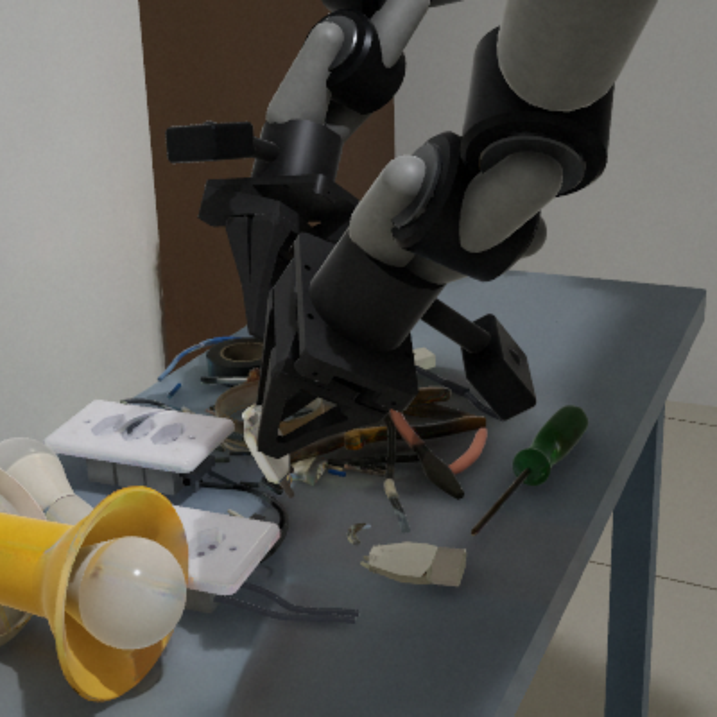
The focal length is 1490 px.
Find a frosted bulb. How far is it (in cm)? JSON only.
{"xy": [113, 604], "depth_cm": 77.9}
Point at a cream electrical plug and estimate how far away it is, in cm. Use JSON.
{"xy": [397, 558], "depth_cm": 91.4}
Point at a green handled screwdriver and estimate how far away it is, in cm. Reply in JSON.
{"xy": [538, 466], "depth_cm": 101.3}
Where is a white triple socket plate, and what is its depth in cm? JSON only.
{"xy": [129, 431], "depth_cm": 105.5}
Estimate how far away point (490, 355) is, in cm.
77.9
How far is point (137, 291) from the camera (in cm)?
155.4
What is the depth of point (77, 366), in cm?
148.4
